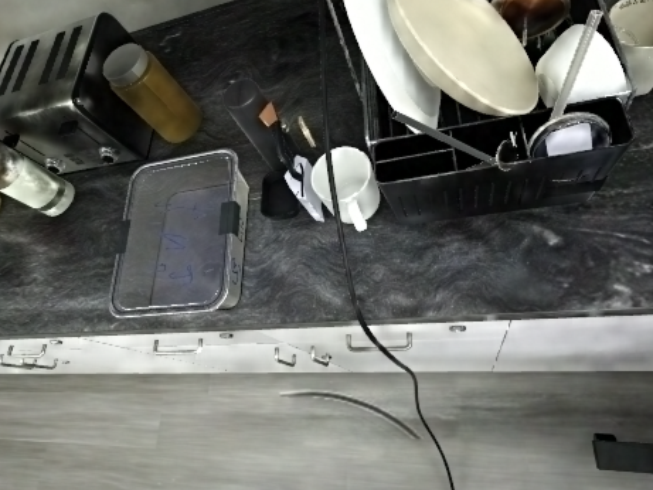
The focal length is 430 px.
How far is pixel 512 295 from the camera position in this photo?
1.856 ft

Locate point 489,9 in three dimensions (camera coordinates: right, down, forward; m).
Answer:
(0.209, -0.304, 0.549)

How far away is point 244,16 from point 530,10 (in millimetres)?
533

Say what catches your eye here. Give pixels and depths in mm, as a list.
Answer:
- large beige plate (449,31): 509 mm
- clear plastic box (196,248): 644 mm
- sugar jar (50,187): 829 mm

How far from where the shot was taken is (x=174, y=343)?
88.9cm

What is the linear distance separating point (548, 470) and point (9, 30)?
1691mm

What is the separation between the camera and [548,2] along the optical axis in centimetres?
51.7

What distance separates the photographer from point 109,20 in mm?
776

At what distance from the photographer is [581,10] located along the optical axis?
0.55 m

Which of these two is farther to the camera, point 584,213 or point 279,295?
point 279,295

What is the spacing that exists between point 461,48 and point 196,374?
1.47 metres

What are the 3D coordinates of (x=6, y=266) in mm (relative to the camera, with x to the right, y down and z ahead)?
(-671, 45, 869)

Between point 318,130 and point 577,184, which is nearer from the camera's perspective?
point 577,184

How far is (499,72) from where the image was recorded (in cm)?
53.1

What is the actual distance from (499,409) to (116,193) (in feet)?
3.86

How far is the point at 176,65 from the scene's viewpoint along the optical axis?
0.94m

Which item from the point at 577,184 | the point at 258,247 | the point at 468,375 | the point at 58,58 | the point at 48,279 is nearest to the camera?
the point at 577,184

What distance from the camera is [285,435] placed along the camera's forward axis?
143.4 centimetres
